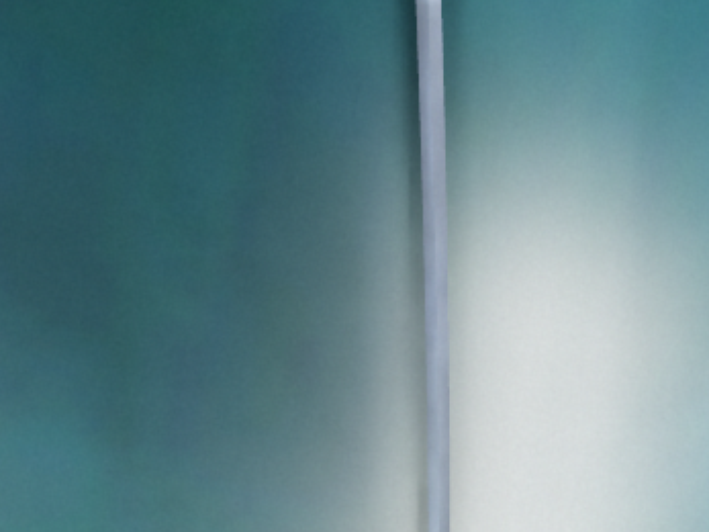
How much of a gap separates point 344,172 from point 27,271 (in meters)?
0.02

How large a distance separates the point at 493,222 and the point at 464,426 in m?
0.01

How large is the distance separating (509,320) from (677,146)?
16 mm

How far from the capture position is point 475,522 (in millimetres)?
126

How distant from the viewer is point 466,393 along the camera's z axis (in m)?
0.12

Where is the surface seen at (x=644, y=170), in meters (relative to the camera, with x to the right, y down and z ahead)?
(0.018, -0.006, 0.114)

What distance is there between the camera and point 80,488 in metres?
0.13

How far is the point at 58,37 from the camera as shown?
4.41 inches

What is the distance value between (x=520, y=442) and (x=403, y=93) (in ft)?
0.09

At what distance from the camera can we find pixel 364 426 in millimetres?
123

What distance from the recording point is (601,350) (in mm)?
120

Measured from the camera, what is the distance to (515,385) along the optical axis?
0.12 m

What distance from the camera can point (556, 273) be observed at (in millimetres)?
117

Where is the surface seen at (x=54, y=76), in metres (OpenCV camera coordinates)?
(-0.018, -0.012, 0.113)

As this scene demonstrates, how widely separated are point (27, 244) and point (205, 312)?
12 millimetres

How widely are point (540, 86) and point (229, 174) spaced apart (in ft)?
0.07

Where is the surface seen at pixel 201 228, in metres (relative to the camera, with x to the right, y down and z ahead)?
(-0.010, -0.002, 0.117)

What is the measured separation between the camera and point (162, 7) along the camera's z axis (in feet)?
0.36
